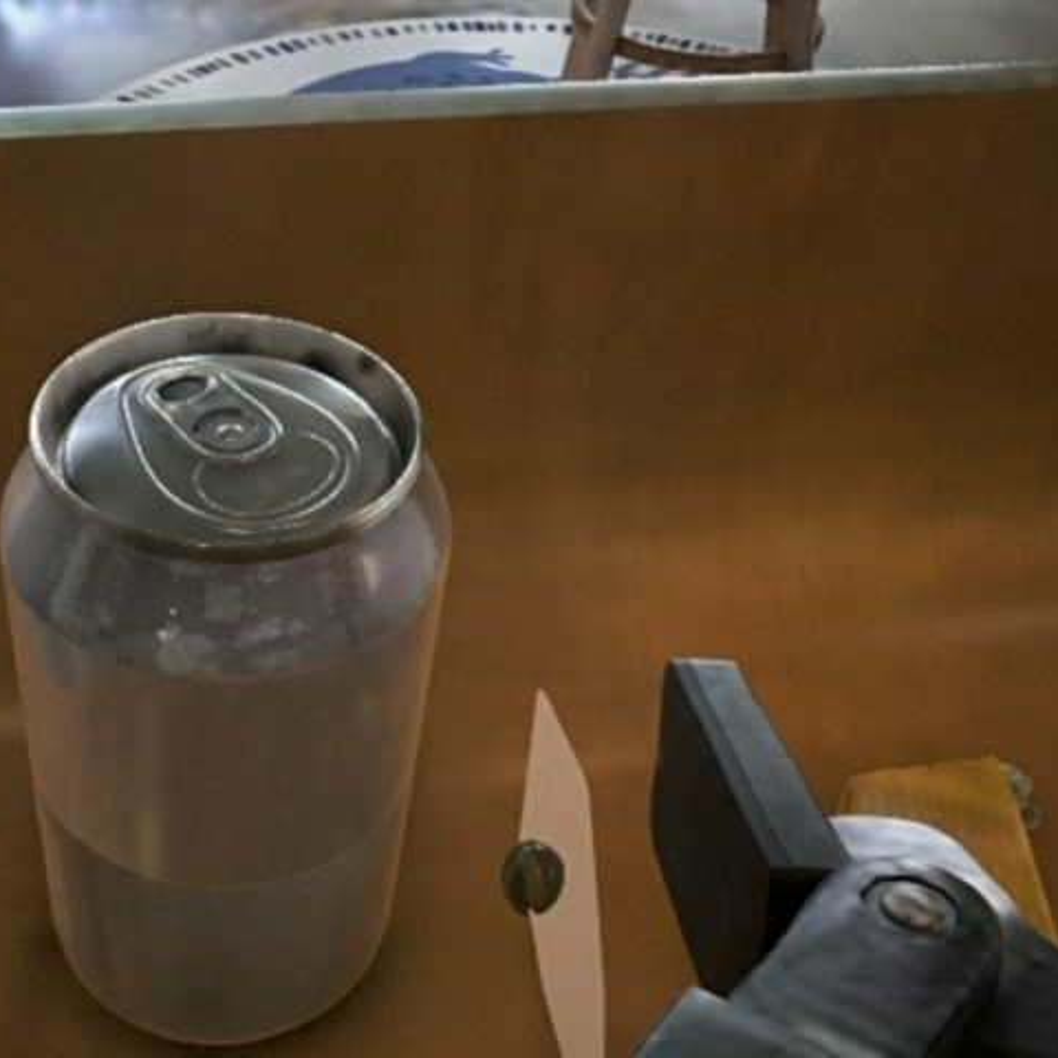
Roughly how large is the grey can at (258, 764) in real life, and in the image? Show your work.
Actual size: about 12.4 cm
Endpoints: (192, 315), (297, 1026)
Apparent size = sqrt((297 - 192)^2 + (1026 - 315)^2) = 719 px
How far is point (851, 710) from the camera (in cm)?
29.9
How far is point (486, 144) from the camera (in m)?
0.241
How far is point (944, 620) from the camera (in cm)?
30.9
